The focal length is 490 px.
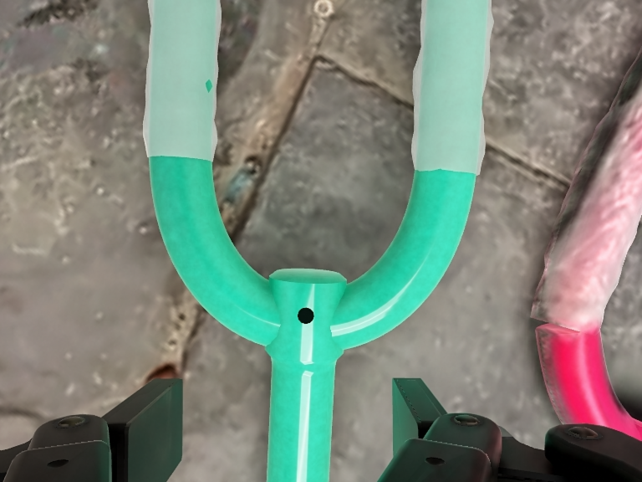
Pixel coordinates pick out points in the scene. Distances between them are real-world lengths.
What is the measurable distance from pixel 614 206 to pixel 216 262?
6.28 inches

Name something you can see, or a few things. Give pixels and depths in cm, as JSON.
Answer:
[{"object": "teal bicycle fork", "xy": [181, 34], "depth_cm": 17.5}]

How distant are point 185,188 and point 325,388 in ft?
0.30

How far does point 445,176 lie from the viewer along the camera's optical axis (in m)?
0.18

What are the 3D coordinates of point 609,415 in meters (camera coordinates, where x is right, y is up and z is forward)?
(0.119, -0.072, 0.200)

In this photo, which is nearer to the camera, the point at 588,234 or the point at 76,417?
the point at 76,417

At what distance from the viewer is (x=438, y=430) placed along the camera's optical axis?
0.276 ft

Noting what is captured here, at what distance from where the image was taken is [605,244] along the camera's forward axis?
0.644 feet

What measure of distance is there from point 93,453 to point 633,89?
23.0 centimetres

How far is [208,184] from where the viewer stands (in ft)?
0.61

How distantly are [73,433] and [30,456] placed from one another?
0.80 inches

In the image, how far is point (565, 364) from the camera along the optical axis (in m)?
0.20

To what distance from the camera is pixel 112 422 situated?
0.320ft

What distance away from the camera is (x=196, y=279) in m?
0.18

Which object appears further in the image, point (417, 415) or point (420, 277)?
point (420, 277)

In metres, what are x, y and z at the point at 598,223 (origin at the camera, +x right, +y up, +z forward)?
(0.112, 0.007, 0.196)

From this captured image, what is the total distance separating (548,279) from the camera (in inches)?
8.15

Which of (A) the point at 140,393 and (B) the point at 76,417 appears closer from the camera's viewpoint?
(B) the point at 76,417
